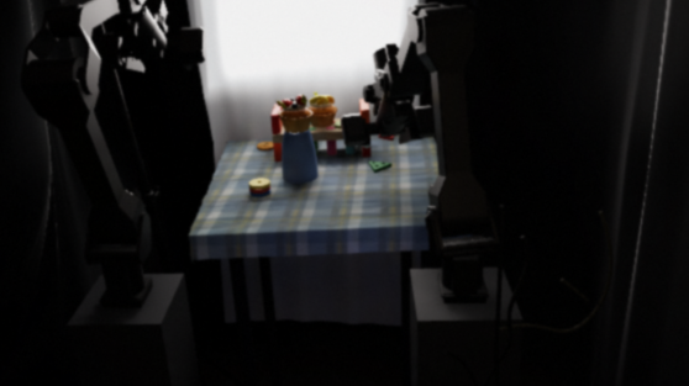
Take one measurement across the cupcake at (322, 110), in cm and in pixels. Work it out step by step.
Physical span: about 7.2 cm
Opposite edges: (322, 95), (322, 127)
Span in pixels = 127 - 95 = 32 px
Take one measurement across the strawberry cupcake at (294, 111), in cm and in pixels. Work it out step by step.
Physical span: about 7.1 cm
Opposite edges: (291, 98), (300, 131)
Span in pixels = sqrt((300 - 291)^2 + (131 - 98)^2) = 34 px
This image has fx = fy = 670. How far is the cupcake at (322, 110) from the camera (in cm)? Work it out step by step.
Depth = focal length * physical span / span in pixels = 670 * 7.2 / 32 = 150.8 cm
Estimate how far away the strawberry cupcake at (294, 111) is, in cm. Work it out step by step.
Depth = focal length * physical span / span in pixels = 670 * 7.1 / 34 = 139.9 cm
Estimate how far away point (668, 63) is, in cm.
116.0
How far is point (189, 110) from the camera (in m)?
1.803
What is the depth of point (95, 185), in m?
0.920
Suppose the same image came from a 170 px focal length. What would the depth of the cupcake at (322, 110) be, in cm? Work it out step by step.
Depth = focal length * physical span / span in pixels = 170 * 7.2 / 32 = 38.2 cm
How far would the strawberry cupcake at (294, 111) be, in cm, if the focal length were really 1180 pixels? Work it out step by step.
Depth = focal length * physical span / span in pixels = 1180 * 7.1 / 34 = 246.4 cm
